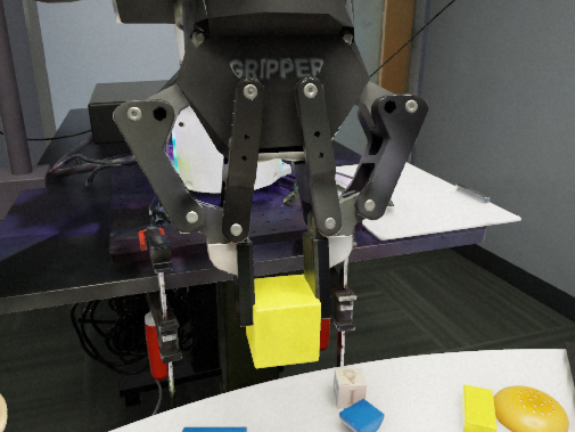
Depth-wise, of the orange toy bun seen at (511,402) and the point at (418,324), the nearer is the orange toy bun seen at (511,402).
The vector from the white board seen at (440,200) to the small yellow block seen at (279,299) has a length of 53 cm.
From the viewpoint of this photo, the blue small block seen at (354,415) is 50 cm away.
The image puts the point at (89,415) at a depth of 146 cm.
